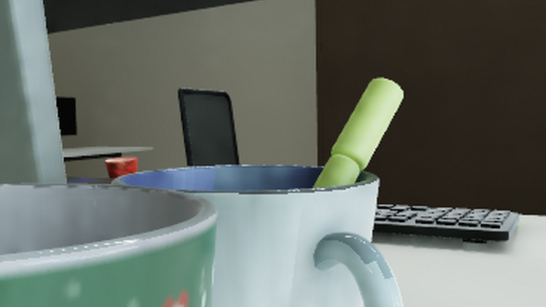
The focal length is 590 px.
**Question:** Depth of pixel column 472, row 199 from the viewer? Round it.
**Answer:** around 155 cm

**Question:** How much farther from the viewer is pixel column 444, row 177 than the highlighter located at column 383, row 101? Round it.
**Answer:** around 132 cm

**Question:** Pixel column 389, row 106 or the keyboard located at column 431, row 223, farther from camera?
**Answer:** the keyboard located at column 431, row 223

**Question:** Who is nearer to the camera, pixel column 8, row 168 or pixel column 30, row 218?
**Answer:** pixel column 30, row 218

